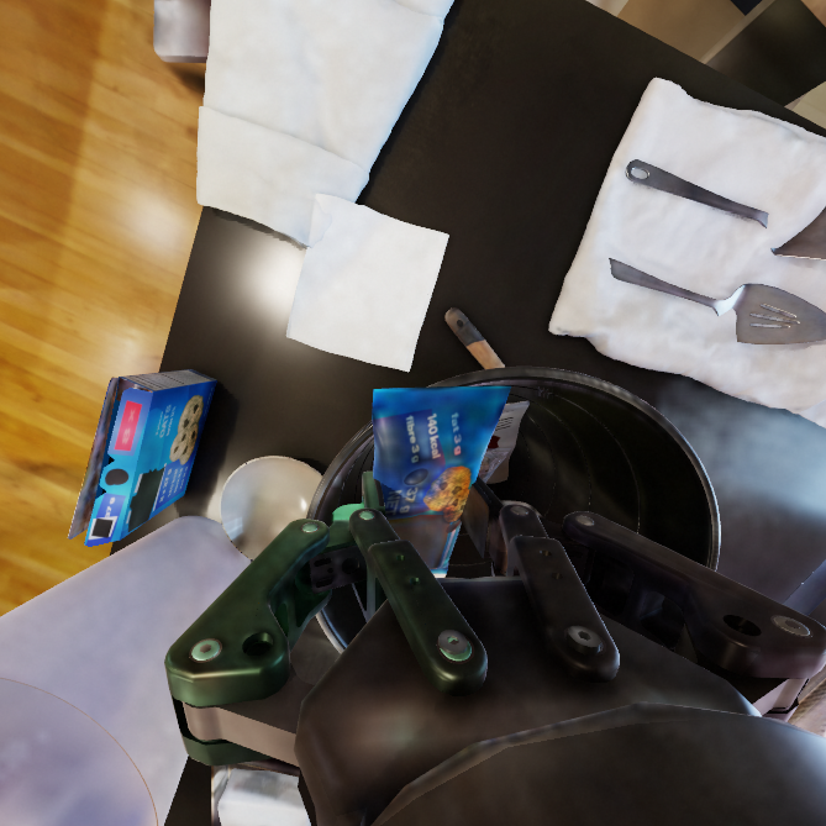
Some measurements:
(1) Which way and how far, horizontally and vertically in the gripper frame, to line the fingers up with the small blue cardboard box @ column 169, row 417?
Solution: 0.232 m left, 0.039 m down.
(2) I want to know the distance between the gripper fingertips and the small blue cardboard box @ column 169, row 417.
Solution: 0.365 m.
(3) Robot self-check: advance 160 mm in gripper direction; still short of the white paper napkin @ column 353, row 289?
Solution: Yep.
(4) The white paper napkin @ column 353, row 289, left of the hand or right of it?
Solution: Left.
